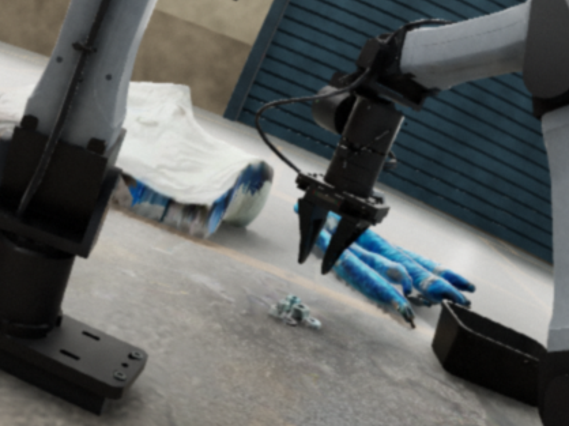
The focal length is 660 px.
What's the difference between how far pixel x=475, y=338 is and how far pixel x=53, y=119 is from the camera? 34.2 centimeters
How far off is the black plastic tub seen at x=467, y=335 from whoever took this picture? 74.6 centimeters
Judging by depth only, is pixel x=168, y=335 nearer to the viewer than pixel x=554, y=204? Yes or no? no
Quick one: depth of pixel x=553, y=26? 50.2 centimeters
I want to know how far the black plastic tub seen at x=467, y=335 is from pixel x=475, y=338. 1.0 centimeters
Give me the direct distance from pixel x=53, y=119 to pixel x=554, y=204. 36.8 centimeters
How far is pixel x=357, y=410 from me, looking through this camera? 57.4 centimeters
